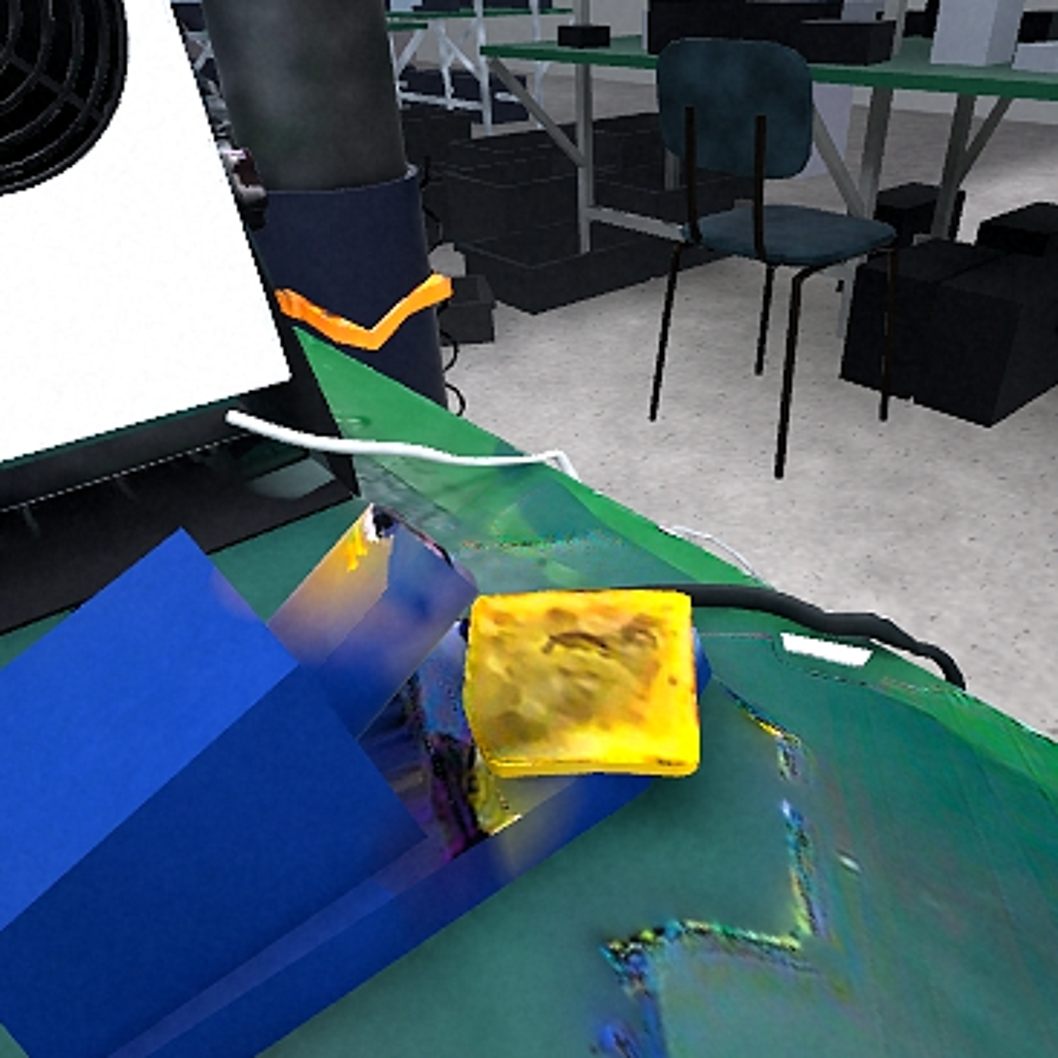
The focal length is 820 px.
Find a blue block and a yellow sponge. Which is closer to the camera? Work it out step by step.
Blue block: pixel (117, 799), depth ≈ 12.9 cm
Yellow sponge: pixel (622, 657), depth ≈ 22.0 cm
Comparison: 12.9 < 22.0
Answer: blue block
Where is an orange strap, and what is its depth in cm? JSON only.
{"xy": [290, 302], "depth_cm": 30.5}
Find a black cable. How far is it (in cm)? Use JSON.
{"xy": [859, 625], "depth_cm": 24.7}
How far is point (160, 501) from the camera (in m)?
0.326
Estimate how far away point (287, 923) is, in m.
0.160
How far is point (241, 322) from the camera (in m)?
0.298
